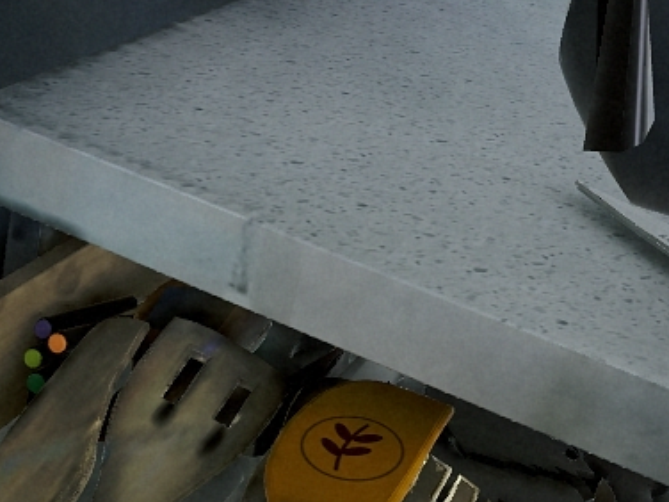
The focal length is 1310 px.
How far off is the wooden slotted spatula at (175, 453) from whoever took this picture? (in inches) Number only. 21.7
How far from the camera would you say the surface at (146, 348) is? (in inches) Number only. 23.9
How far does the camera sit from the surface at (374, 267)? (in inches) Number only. 20.1
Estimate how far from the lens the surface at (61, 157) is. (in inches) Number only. 21.6
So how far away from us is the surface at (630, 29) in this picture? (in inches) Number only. 3.2
